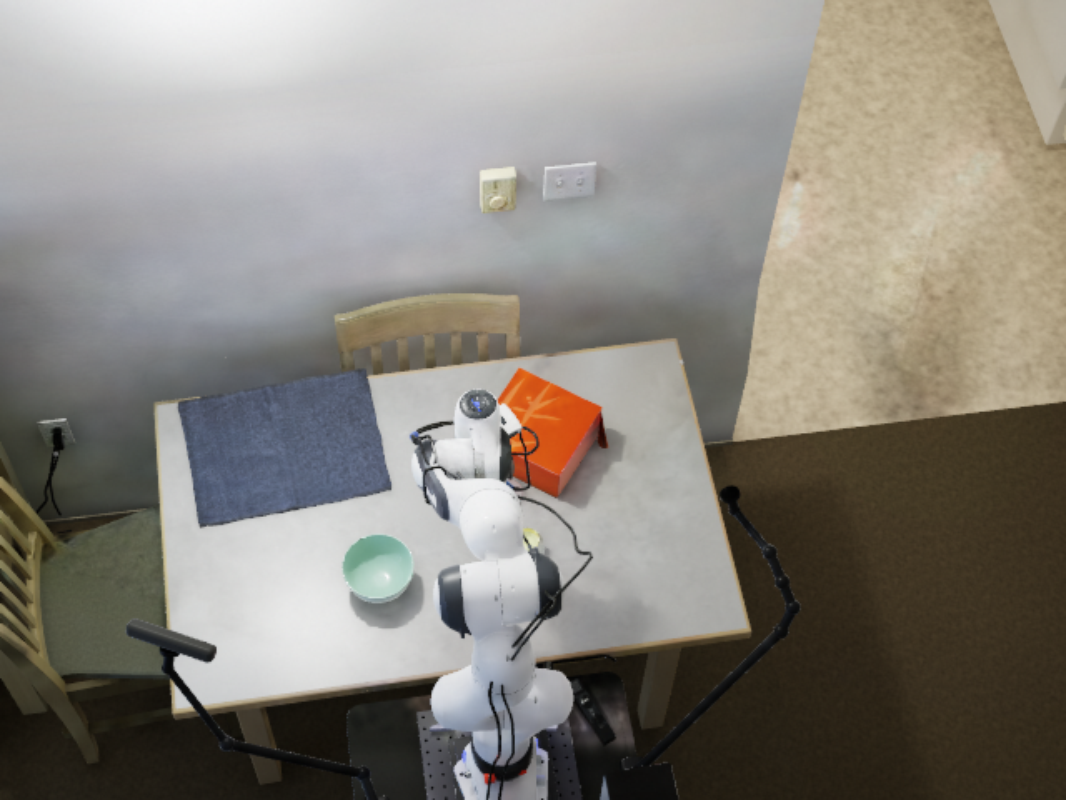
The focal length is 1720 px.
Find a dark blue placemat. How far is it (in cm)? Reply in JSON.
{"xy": [330, 414], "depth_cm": 387.0}
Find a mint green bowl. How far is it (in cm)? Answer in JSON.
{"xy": [365, 559], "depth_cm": 366.2}
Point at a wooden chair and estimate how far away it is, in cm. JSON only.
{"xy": [452, 309], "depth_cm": 389.4}
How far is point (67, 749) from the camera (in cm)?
422.8
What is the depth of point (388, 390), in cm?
391.1
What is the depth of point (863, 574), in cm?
453.4
